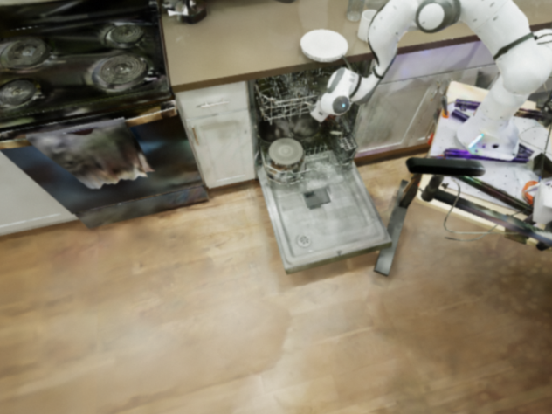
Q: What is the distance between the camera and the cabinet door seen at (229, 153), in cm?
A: 183 cm.
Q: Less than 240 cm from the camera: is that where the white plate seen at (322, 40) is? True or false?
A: True.
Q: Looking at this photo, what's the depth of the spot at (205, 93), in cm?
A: 144 cm.
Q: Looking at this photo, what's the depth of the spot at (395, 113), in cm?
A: 189 cm.
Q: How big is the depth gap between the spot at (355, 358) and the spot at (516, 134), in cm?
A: 49 cm.
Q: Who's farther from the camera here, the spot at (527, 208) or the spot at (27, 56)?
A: The spot at (27, 56).
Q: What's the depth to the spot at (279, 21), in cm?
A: 158 cm.
